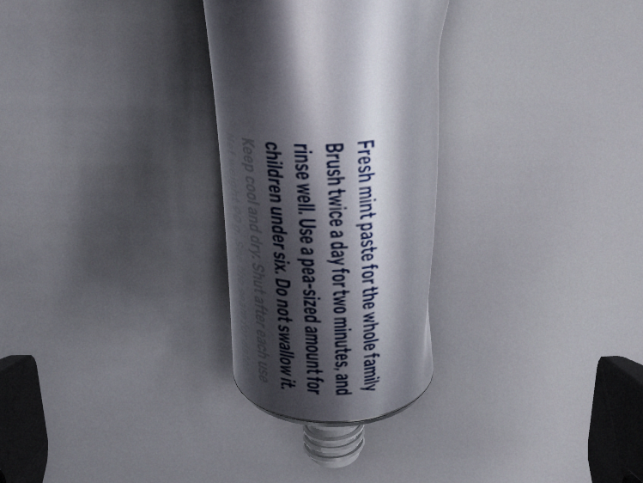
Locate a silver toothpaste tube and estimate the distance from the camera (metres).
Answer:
[300, 88], 0.144 metres

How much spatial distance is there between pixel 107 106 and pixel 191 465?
8.1cm

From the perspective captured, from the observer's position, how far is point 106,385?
207 mm

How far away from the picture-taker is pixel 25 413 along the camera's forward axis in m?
0.118

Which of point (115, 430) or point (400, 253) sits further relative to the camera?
point (115, 430)

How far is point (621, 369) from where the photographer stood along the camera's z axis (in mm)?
111

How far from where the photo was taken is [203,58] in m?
0.172

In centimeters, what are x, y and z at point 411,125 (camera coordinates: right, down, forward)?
(1.3, -1.7, 15.1)

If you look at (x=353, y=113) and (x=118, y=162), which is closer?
(x=353, y=113)

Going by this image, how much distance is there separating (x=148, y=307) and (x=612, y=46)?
0.313 ft

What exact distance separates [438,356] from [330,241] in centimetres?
6.0

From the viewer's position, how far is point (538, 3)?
16.6 centimetres

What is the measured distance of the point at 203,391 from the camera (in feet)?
0.681

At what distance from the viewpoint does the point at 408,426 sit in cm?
21.2

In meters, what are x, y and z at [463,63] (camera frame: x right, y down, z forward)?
(0.023, -0.029, 0.171)

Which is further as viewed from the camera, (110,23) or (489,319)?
(489,319)

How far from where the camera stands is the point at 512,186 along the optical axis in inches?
7.20
